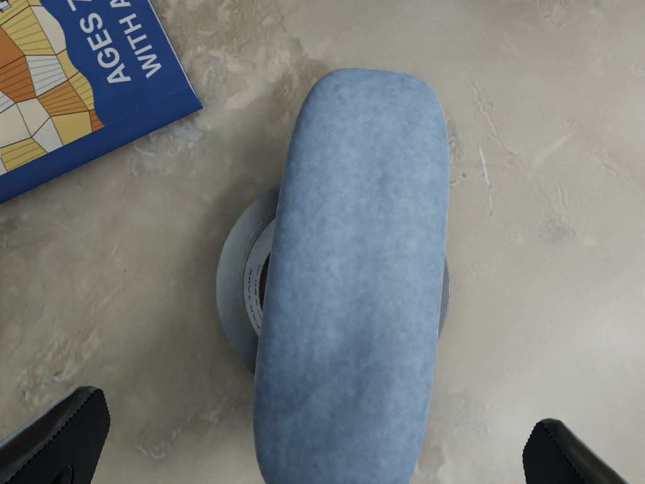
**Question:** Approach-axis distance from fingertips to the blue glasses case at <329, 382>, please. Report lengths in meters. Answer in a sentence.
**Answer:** The gripper's remaining advance to be level with the blue glasses case at <329, 382> is 0.040 metres.

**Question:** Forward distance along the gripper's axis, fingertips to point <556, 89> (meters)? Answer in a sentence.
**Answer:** Only counting the approach direction, point <556, 89> is forward of the fingertip plane by 0.201 metres.

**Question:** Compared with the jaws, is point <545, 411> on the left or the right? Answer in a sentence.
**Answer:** Measured against the claw, point <545, 411> lies right.

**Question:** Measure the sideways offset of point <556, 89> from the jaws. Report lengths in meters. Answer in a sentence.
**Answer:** Measured left/right from the fingertips, point <556, 89> sits 0.122 metres right.

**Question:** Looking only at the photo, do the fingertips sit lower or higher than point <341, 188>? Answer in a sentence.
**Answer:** The fingertips are lower in the photo.

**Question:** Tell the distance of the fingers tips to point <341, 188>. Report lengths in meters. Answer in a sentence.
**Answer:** Point <341, 188> lies roughly 0.084 metres from the fingertips.

